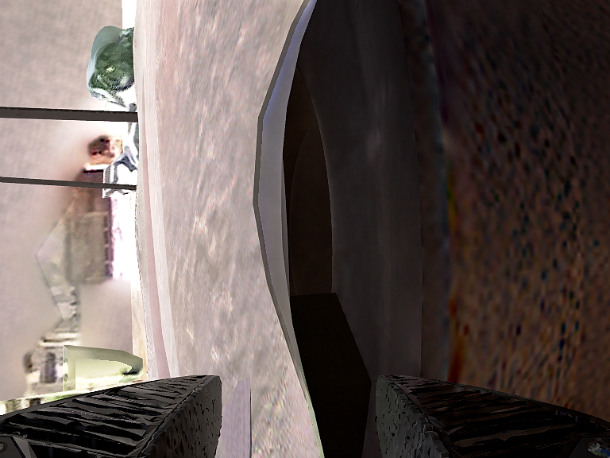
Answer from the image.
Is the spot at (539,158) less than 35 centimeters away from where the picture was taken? yes
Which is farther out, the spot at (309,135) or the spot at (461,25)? the spot at (309,135)
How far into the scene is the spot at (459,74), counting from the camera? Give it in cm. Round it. 19 centimeters
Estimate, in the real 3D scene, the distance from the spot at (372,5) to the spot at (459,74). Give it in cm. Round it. 4 centimeters
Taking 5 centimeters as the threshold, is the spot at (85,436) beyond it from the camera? yes
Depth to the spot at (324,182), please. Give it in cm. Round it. 40 centimeters
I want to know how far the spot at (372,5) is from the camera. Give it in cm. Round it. 20 centimeters
